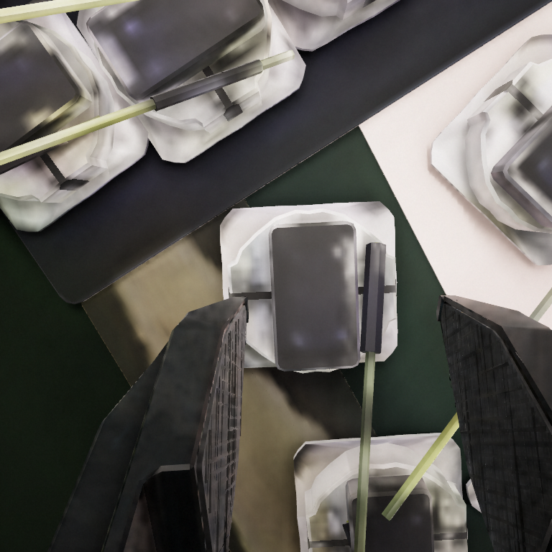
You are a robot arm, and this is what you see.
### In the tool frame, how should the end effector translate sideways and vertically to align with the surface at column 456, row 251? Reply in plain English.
Move the gripper 0.038 m right and 0.020 m down.

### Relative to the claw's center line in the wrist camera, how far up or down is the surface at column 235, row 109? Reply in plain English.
0.021 m up in the wrist view.

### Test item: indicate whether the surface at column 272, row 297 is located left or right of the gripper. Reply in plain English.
Left, I think.

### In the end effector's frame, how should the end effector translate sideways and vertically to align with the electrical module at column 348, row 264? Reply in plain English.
Shift 0.003 m right and 0.012 m down.

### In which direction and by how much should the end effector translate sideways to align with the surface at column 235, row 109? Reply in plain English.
For the surface at column 235, row 109: 0.027 m left.

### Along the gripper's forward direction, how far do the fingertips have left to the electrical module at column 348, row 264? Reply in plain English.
Looks like 0.031 m.

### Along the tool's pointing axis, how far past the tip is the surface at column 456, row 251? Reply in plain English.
0.056 m forward.

